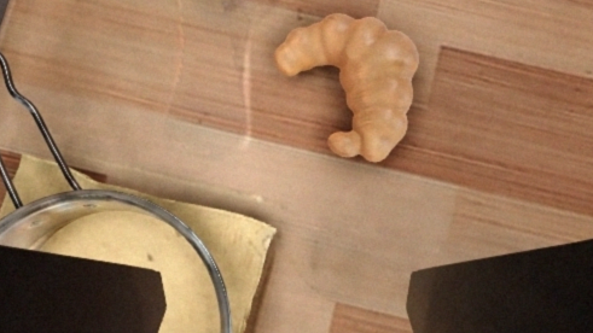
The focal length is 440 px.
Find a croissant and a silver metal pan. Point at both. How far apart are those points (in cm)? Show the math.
Croissant: at (370, 75), depth ≈ 16.7 cm
Silver metal pan: at (57, 211), depth ≈ 15.8 cm
Difference in the image plane ≈ 12.6 cm
Depth difference = 16.7 − 15.8 = 0.9 cm
Straight-line distance = √(difference in the image plane² + depth difference²) = √(12.6² + 0.9²) = 12.6 cm
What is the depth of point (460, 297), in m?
0.074
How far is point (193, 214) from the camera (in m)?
0.173
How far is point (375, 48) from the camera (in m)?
0.165
